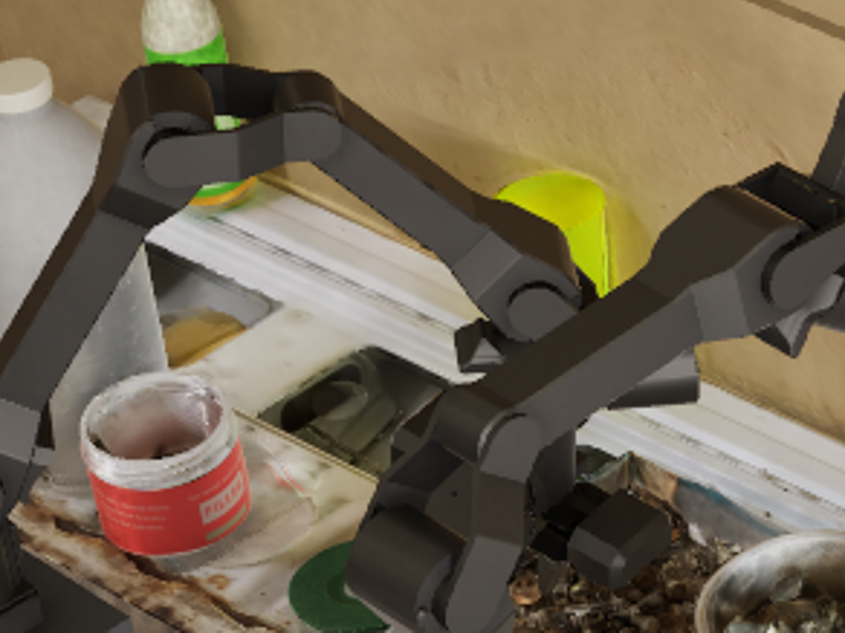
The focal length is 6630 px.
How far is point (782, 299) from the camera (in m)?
3.536
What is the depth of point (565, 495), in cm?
414.9
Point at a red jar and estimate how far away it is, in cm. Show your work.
Position in the image: (137, 429)
Opposite edges: (146, 372), (182, 554)
Span in the image = √((182 − 146)² + (554 − 372)²) = 186 px
Actual span ≈ 12.9 cm
Depth = focal length × actual span / span in the image = 6630 × 12.9 / 186 = 459.8 cm
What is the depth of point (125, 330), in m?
4.376
